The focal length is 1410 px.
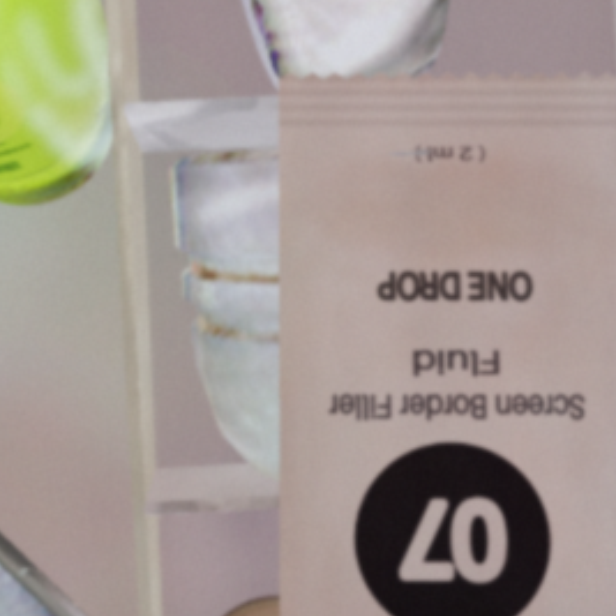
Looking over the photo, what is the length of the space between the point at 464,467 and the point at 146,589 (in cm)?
4.9

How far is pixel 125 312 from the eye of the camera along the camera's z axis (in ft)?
0.582

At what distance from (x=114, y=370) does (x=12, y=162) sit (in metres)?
0.055

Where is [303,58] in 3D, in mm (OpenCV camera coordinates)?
(-1, -32, 180)

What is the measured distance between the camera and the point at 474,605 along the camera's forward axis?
15.8 cm

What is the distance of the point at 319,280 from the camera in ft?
0.522

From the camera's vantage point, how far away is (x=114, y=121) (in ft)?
0.567

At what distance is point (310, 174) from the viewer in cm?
16.1

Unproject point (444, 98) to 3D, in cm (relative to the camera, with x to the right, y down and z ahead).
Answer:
(1.6, -2.4, 16.2)

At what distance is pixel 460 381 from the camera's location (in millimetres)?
159

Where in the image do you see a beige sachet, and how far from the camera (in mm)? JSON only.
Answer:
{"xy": [497, 266], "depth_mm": 160}

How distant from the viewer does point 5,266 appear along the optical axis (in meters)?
0.214

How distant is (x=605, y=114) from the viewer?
0.534 ft
